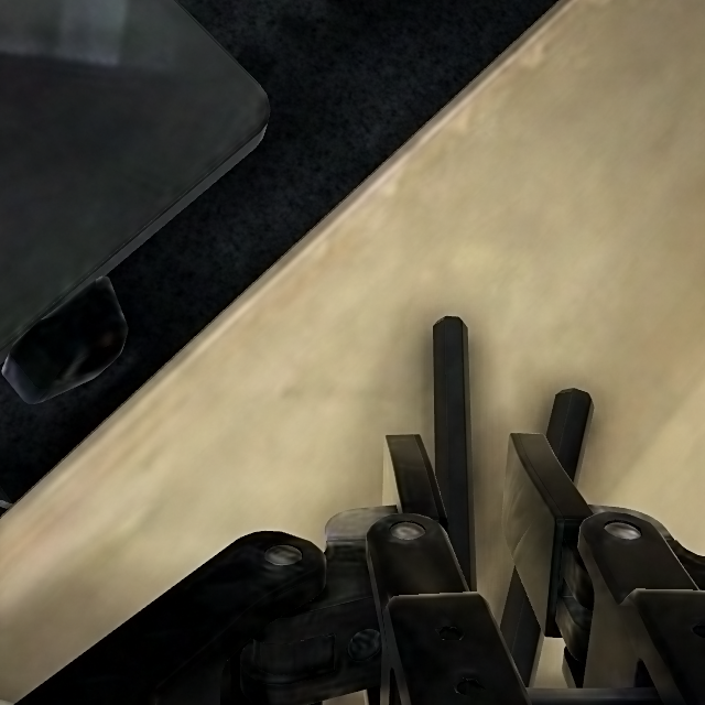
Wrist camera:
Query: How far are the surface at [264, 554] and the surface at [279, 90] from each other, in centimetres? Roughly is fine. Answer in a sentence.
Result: A string stretched from the surface at [264, 554] to the surface at [279, 90] would measure 116 cm.
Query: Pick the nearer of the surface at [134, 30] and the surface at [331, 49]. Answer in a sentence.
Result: Between the surface at [134, 30] and the surface at [331, 49], the one more in the foreground is the surface at [134, 30].
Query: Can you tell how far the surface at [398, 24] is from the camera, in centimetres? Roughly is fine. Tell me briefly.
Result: The camera depth at the surface at [398, 24] is 127 cm.
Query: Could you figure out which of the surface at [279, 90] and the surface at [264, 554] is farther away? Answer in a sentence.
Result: Between the surface at [279, 90] and the surface at [264, 554], the object deeper in the scene is the surface at [279, 90].
